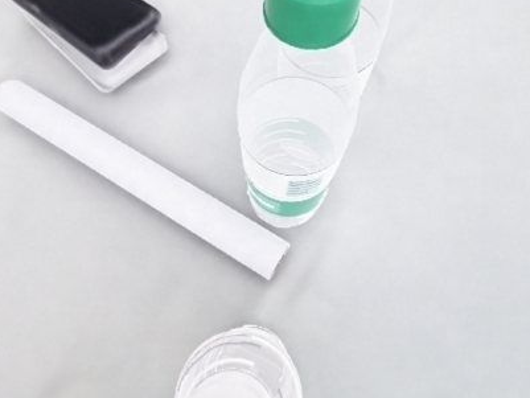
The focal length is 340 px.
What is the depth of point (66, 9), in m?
0.350
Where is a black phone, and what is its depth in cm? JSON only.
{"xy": [98, 24], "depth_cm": 34.4}
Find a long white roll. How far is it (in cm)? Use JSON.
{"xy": [123, 165], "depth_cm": 29.1}
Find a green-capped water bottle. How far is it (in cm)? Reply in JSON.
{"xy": [279, 114], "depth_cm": 14.8}
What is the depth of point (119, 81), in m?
0.349
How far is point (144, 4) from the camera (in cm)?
35.3
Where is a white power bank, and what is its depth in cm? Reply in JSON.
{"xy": [152, 44], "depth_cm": 35.1}
